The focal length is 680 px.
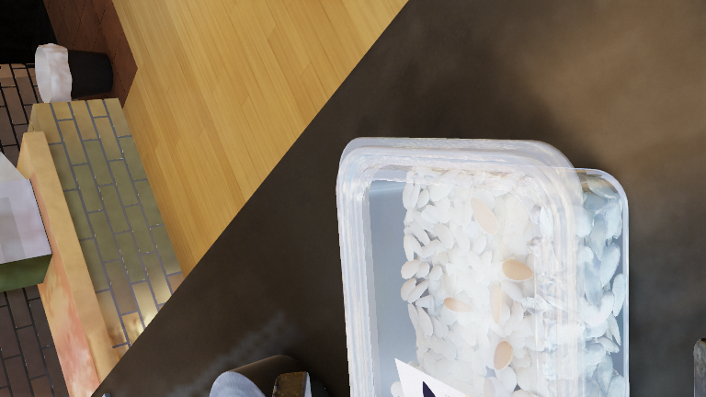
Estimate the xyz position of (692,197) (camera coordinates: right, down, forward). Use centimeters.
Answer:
(13.3, -0.1, 26.4)

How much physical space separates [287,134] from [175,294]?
3.869 feet

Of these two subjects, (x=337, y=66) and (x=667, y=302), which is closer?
(x=667, y=302)

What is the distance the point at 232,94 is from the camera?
2071mm

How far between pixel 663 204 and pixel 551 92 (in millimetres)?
71

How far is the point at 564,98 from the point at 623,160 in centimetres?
3.9

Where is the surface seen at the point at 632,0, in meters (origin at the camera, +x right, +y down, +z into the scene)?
(0.112, -0.080, 0.271)

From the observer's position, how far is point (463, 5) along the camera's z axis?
342 millimetres

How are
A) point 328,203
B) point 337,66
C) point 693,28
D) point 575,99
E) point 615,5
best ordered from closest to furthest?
point 693,28
point 615,5
point 575,99
point 328,203
point 337,66

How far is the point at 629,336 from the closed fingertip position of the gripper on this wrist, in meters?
0.159

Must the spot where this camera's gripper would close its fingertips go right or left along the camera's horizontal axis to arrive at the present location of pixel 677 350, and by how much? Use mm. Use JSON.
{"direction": "right", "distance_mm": 100}

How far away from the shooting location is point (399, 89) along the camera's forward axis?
0.389 m

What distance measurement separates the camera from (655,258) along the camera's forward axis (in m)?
0.280

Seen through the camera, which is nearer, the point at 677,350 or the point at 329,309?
the point at 677,350

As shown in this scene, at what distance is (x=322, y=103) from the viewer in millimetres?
1709

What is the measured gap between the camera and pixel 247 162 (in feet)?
6.762

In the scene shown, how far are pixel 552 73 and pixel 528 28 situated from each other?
0.025 meters

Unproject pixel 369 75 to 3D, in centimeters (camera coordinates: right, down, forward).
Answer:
(1.0, -7.4, 40.9)

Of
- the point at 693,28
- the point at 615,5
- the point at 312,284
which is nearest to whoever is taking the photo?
the point at 693,28

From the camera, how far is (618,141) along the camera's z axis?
28.6 centimetres

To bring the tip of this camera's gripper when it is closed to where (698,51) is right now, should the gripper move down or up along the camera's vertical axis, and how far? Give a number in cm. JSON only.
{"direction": "up", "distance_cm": 9.7}

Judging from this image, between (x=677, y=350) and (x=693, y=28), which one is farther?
(x=677, y=350)

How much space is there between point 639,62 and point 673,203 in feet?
0.192

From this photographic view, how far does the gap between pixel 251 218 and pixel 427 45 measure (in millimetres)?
247

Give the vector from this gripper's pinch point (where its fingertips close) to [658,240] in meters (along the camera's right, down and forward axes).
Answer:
(0.092, -0.025, 0.114)

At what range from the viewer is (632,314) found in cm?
29.2

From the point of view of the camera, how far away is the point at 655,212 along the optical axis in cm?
27.7
